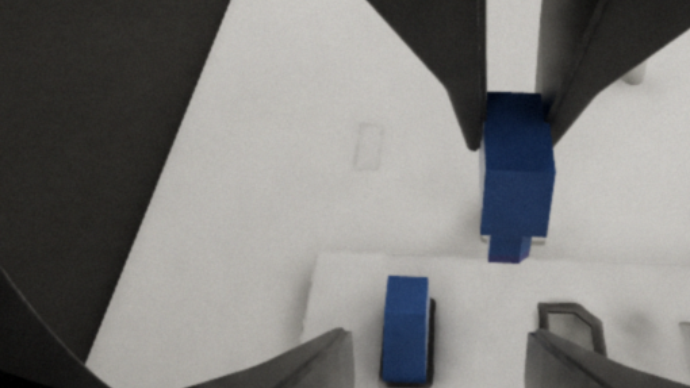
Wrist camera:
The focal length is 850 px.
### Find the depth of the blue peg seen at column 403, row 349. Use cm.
18.2 cm, roughly.

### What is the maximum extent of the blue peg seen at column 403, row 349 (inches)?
It's 0.9 in long.

